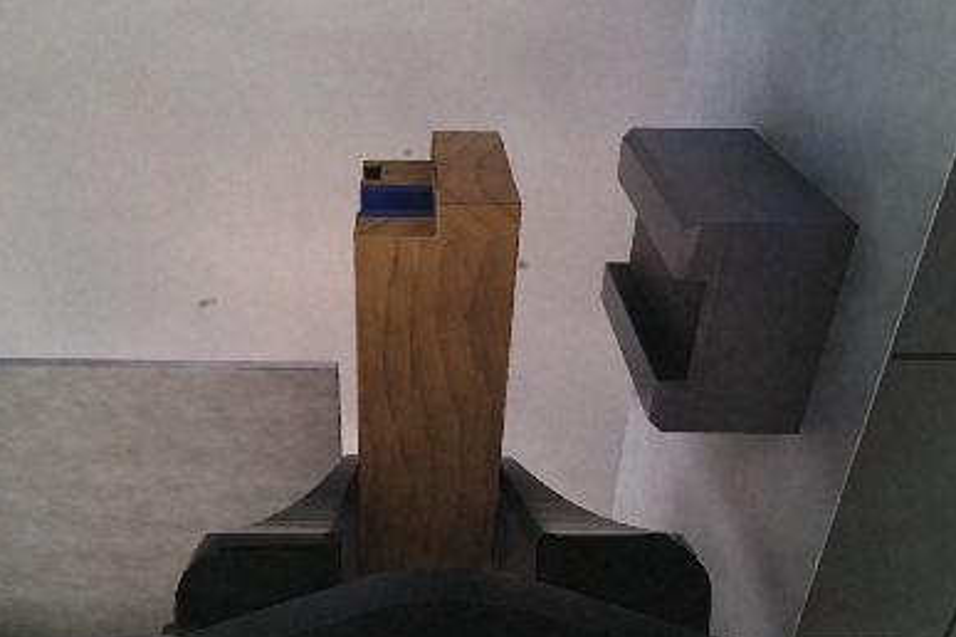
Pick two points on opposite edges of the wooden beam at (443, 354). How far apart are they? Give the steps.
Physical size ≈ 2.6 cm
Edges: (356, 354), (508, 354)
Apparent size = 508 - 356 = 152 px
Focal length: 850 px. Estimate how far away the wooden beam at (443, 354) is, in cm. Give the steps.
Distance from the camera = focal length · physical size / apparent size = 850 · 2.6 / 152 = 14.5 cm
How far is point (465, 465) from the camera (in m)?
0.156
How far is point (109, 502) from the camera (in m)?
0.209
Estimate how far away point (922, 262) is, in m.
0.110
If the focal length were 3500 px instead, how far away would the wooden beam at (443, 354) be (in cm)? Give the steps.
Distance from the camera = focal length · physical size / apparent size = 3500 · 2.6 / 152 = 59.9 cm
